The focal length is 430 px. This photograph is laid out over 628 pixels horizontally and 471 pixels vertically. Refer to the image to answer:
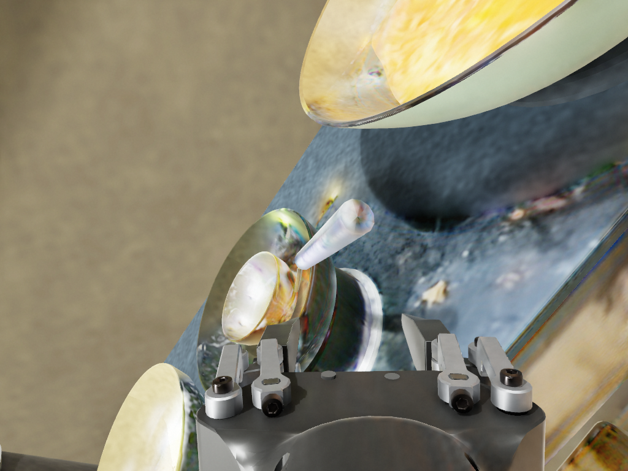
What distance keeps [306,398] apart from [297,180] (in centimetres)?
68.6

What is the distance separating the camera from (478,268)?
16.11 inches

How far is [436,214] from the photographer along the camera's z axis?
1.581 feet

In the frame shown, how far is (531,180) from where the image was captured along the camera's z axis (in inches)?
15.93

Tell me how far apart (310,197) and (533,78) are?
468mm

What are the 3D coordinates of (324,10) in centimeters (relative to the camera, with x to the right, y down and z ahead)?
(1.4, -30.1, 58.3)

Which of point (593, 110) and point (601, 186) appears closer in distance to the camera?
point (601, 186)

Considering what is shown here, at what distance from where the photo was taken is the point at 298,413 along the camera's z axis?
116 mm

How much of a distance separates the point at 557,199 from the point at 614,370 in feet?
0.63

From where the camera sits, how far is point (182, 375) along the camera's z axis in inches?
21.75

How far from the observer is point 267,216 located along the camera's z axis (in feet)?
1.73

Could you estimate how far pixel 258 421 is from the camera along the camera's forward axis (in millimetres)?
113

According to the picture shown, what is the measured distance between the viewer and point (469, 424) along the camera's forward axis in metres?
0.11

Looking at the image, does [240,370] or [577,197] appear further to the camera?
[577,197]

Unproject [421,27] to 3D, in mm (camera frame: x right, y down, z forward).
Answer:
(131, -254, 530)

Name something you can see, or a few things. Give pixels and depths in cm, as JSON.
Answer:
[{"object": "small pan", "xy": [260, 292], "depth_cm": 55.2}]

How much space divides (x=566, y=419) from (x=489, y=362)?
1.316 feet
